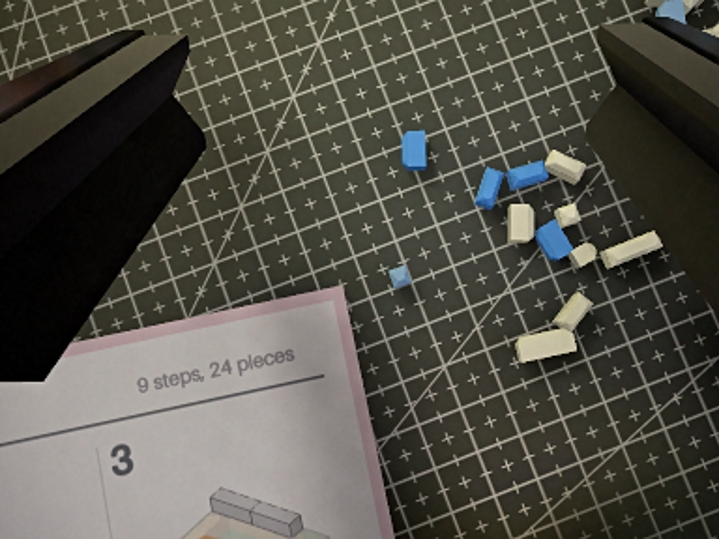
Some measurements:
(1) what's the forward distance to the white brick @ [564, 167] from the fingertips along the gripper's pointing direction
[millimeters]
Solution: 13mm
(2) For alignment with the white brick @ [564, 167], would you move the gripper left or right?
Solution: Right
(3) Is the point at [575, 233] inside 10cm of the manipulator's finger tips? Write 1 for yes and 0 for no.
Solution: 1
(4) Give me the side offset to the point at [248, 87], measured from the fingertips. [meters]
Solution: Left 0.034m
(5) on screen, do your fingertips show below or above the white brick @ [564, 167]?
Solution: Above
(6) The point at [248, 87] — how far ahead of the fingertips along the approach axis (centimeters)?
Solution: 3.0cm
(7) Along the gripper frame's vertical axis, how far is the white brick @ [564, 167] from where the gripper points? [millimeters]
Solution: Down 23mm
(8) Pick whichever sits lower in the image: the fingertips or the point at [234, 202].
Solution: The point at [234, 202]
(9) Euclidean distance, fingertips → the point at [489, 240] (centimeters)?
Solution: 4.5cm
